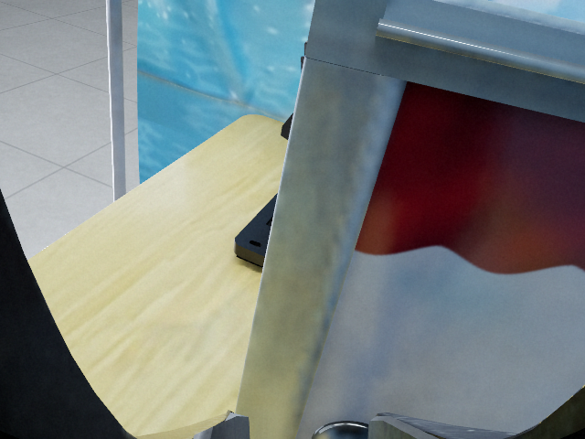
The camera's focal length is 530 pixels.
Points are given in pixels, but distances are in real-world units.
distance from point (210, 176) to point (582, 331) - 438 mm
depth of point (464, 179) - 96 mm
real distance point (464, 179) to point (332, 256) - 29 mm
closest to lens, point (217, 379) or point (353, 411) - point (353, 411)
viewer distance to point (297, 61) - 604 mm
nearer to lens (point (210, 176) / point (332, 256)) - point (332, 256)
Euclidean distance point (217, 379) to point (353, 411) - 209 mm
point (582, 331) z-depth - 110 mm
